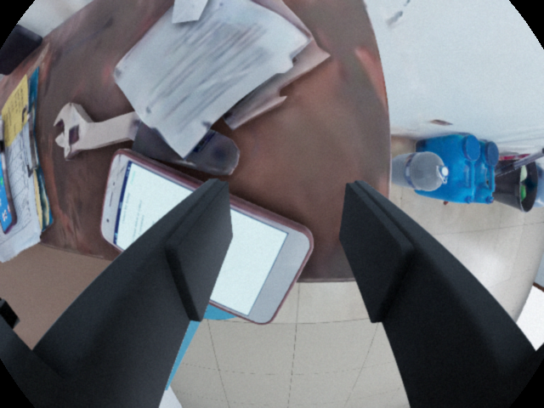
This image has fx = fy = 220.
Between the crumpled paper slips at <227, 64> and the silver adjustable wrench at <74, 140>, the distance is 0.144 metres.
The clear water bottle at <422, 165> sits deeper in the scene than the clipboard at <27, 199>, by 0.599 metres.
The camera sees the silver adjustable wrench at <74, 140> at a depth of 0.122 metres.
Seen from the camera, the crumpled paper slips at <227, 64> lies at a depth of 0.112 metres.
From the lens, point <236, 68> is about 0.111 metres away.
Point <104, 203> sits 0.130 metres from the camera.
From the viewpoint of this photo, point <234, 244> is 0.125 metres away.
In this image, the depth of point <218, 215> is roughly 0.061 metres.
